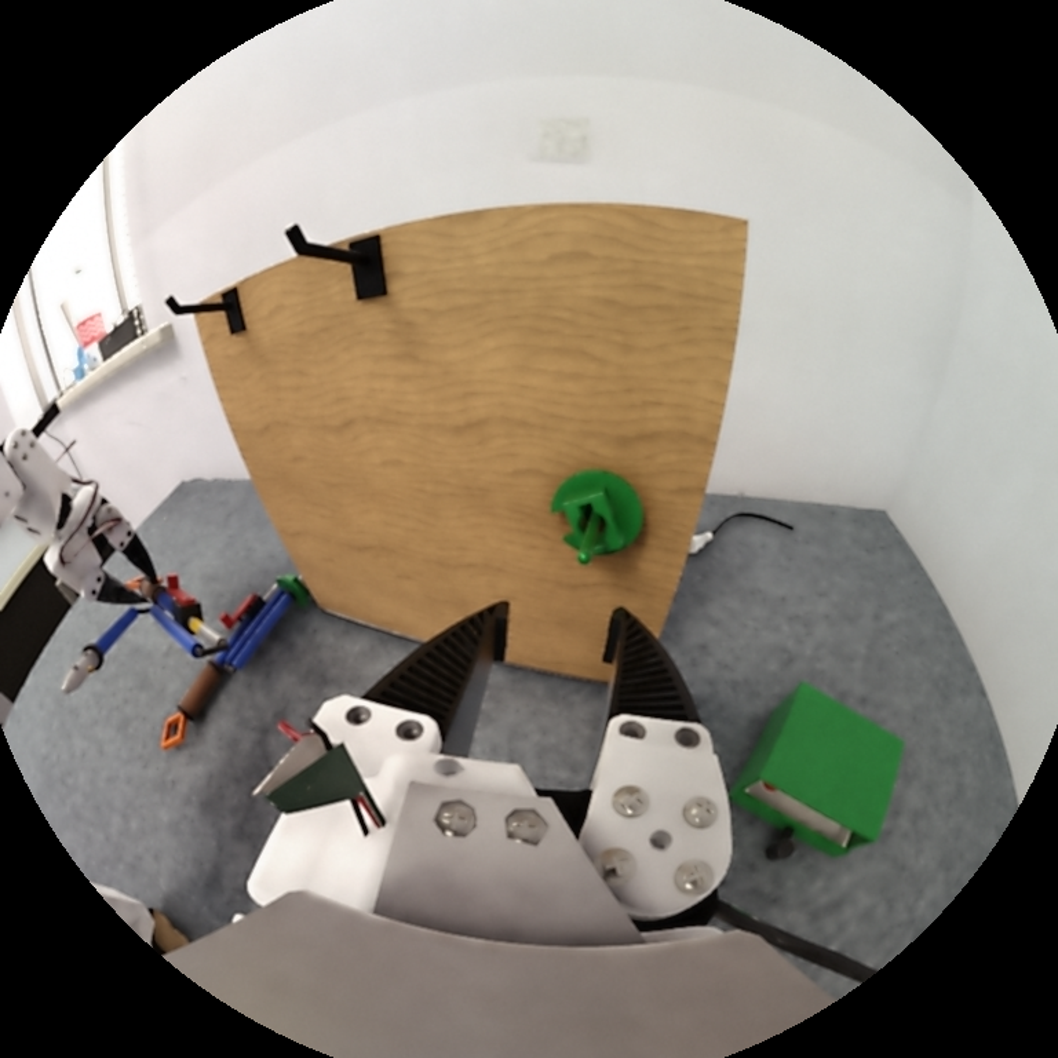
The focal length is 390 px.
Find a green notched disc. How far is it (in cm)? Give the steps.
Position in the image: (624, 499)
Edge pixels: (597, 470), (597, 555)
Size in pixels = 555 - 470 = 85 px
Physical size ≈ 3.2 cm
Depth = focal length * physical size / size in pixels = 390 * 3.2 / 85 = 14.7 cm
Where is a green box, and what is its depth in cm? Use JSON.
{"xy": [814, 766], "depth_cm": 14.1}
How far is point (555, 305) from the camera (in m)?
0.107
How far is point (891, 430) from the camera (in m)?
0.304
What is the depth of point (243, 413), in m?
0.174
